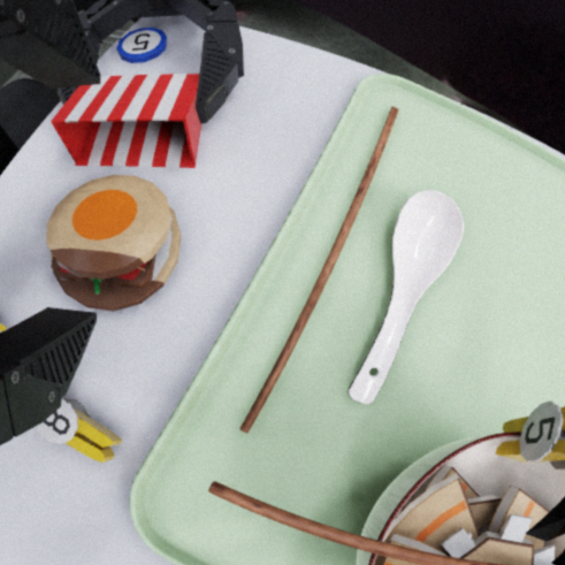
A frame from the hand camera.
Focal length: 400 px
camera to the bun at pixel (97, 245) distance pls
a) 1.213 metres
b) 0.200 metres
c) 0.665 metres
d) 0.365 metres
b
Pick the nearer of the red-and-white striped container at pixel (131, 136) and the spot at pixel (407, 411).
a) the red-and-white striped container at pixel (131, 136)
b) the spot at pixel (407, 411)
b
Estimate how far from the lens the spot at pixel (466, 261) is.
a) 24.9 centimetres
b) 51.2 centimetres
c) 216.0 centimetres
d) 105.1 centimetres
a
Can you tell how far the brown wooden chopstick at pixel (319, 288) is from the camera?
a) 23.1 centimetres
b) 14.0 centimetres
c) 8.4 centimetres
a
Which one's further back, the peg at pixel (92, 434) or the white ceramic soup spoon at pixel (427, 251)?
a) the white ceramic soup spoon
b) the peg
a
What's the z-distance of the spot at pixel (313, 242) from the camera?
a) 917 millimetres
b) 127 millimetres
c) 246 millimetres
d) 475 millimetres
c
